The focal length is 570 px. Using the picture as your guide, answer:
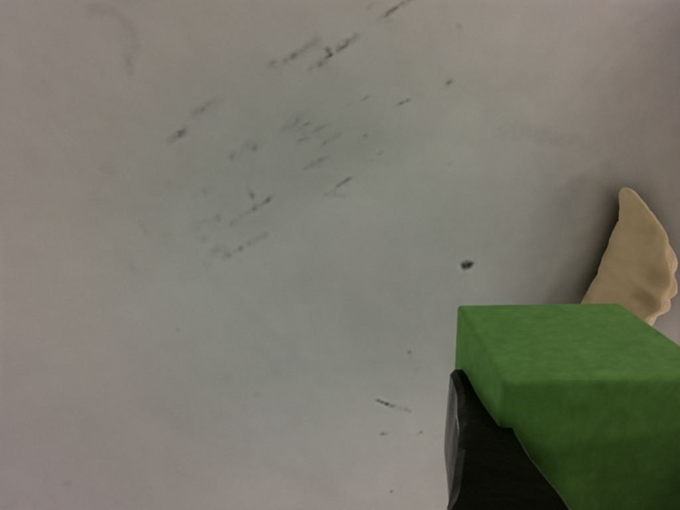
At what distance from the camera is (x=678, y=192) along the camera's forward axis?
0.640 feet

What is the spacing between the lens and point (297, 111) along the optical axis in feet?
0.605

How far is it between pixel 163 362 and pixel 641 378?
6.47 inches

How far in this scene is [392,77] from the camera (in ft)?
0.598

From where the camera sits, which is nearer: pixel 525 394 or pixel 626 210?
pixel 525 394

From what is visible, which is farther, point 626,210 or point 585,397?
point 626,210

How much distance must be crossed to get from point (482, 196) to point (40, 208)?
0.149m

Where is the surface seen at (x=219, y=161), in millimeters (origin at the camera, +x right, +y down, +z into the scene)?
(-40, -31, 188)

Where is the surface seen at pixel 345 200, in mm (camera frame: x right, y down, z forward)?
(2, -19, 192)

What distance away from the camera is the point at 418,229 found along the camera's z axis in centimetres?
19.6

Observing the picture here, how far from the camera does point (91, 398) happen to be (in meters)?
0.209

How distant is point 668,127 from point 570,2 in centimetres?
5.4

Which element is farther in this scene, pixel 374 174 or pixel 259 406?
pixel 259 406

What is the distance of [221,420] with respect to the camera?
0.213 meters

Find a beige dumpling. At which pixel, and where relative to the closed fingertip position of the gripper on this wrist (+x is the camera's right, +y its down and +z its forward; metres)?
[633, 285], offset (0.053, -0.021, 0.065)

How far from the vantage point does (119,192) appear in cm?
19.0

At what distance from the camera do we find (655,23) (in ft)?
0.591

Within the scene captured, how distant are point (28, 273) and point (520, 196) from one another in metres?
0.172
